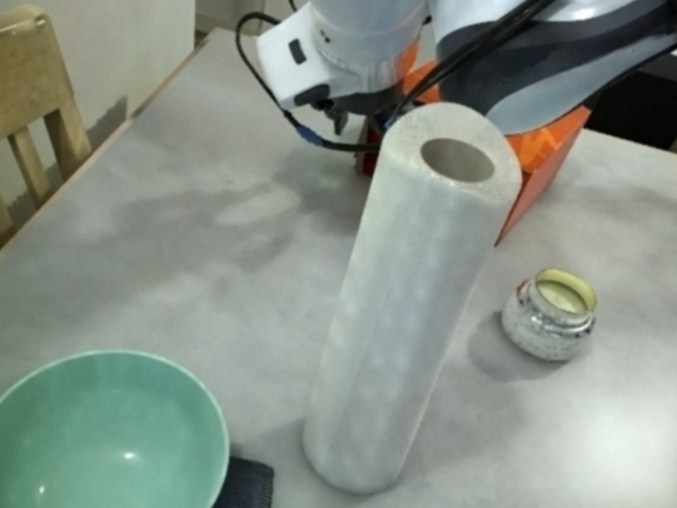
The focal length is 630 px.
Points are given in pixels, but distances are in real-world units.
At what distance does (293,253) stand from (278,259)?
0.064 ft

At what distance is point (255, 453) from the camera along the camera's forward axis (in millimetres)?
476

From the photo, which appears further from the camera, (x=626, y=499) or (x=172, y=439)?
(x=626, y=499)

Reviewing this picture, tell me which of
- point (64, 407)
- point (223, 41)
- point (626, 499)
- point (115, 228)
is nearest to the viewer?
point (64, 407)

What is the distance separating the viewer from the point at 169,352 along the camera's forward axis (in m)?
0.527

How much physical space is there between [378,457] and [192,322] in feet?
0.701

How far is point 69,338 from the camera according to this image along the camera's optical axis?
517mm

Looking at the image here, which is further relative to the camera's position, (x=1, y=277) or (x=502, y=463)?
(x=1, y=277)

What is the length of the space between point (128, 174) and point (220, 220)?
0.122 metres

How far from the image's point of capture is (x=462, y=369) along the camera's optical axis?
0.579m

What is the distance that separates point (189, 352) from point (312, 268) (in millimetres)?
161

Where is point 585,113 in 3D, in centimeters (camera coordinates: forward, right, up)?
(79.2, 30.5, 17.4)

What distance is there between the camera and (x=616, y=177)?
90.0 centimetres

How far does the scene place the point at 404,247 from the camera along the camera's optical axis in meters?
0.323

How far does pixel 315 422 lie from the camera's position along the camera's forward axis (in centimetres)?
45.1

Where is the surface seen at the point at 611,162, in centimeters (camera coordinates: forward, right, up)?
(93.0, 39.5, 13.3)

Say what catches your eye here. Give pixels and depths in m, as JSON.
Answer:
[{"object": "white paper towel roll", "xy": [441, 182], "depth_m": 0.294}, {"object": "silver container", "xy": [547, 309], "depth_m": 0.583}]

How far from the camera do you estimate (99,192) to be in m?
0.658
